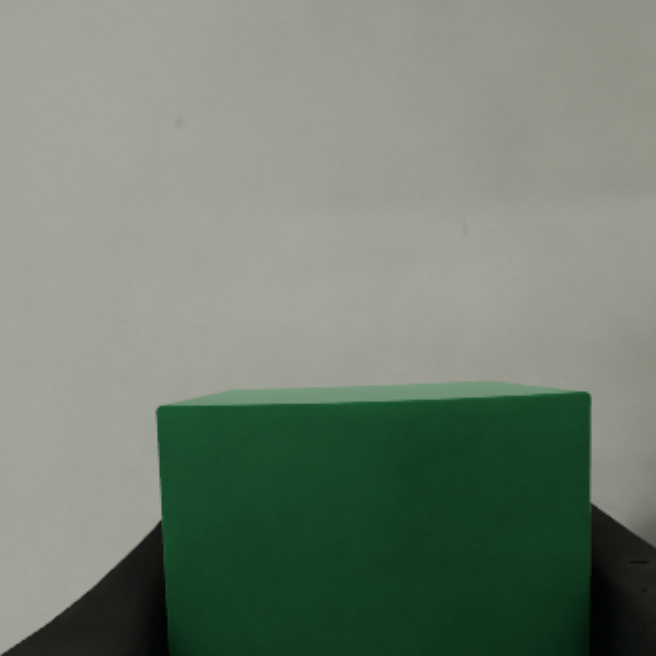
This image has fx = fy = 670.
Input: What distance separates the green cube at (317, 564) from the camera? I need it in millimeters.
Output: 74 millimeters
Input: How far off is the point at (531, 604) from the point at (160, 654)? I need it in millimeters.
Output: 44 millimeters
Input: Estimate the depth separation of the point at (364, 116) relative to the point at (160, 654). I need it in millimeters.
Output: 175 millimeters
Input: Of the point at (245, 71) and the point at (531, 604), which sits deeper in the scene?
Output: The point at (245, 71)
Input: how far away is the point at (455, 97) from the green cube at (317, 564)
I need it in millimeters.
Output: 213 millimeters
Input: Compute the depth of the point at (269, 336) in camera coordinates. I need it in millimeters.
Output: 244 millimeters
